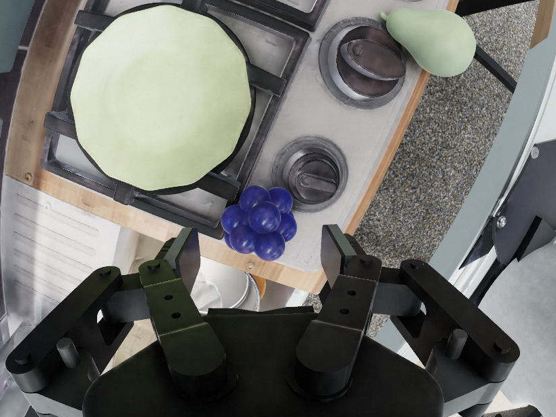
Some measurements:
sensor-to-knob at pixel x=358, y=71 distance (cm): 16.2
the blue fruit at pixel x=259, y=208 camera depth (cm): 16.1
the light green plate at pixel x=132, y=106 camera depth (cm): 14.7
